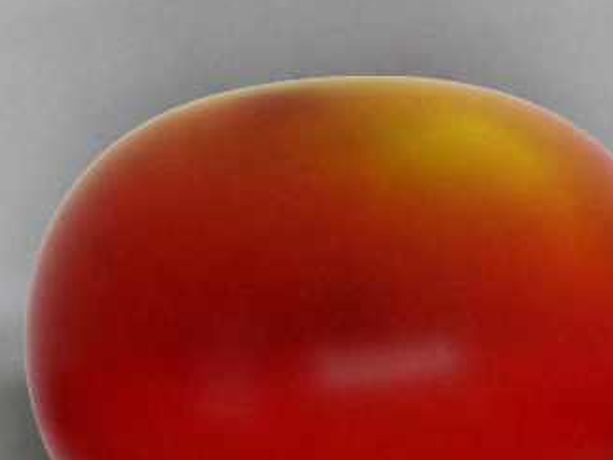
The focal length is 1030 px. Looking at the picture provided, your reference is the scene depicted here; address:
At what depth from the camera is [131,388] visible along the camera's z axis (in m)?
0.092

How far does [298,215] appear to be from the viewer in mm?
89

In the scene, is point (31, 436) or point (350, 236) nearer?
point (350, 236)

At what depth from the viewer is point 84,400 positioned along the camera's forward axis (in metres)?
0.096

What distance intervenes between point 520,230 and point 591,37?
65mm

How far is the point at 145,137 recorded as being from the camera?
104 millimetres

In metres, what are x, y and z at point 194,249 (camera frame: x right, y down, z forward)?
(-0.010, 0.002, 0.091)

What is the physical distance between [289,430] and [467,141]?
31mm

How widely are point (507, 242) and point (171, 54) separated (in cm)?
7.3

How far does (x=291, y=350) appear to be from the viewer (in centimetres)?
8.7

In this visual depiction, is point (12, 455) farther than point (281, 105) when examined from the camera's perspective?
Yes

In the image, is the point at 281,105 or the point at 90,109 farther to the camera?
the point at 90,109

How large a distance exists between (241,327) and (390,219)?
1.6 cm

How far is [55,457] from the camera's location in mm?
105

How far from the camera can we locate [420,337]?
8.6 cm

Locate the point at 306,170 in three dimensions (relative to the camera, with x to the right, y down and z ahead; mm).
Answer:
(0, -5, 92)

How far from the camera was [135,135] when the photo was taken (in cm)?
10.6

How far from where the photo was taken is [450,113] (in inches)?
3.81

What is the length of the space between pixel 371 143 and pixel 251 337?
0.068ft

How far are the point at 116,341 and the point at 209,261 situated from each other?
0.012m

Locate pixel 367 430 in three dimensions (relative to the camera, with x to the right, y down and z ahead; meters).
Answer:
(0.005, 0.017, 0.086)
